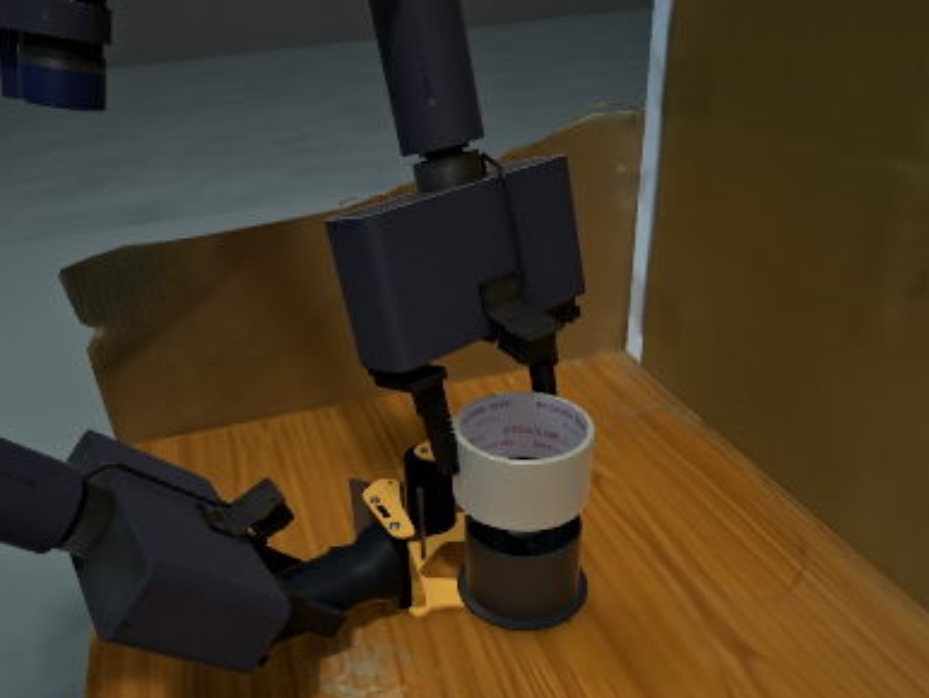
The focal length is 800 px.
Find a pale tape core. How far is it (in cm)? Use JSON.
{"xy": [521, 424], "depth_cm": 52.1}
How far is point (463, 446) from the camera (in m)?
0.462
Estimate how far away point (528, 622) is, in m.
0.510
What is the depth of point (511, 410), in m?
0.516
